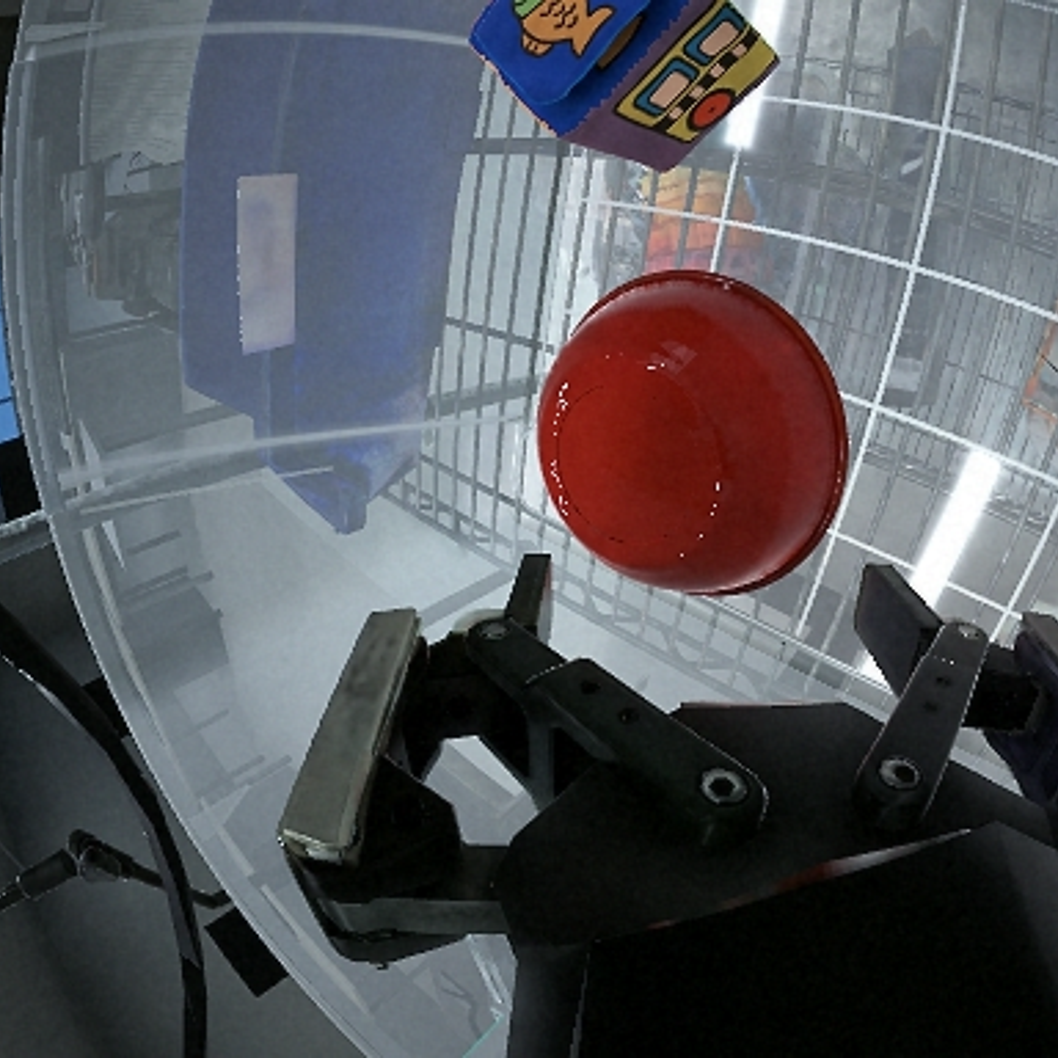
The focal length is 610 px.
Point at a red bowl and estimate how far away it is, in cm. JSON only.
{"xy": [643, 469], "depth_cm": 23.8}
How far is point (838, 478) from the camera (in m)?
0.242
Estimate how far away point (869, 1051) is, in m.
0.026
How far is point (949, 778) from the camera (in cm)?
8.0
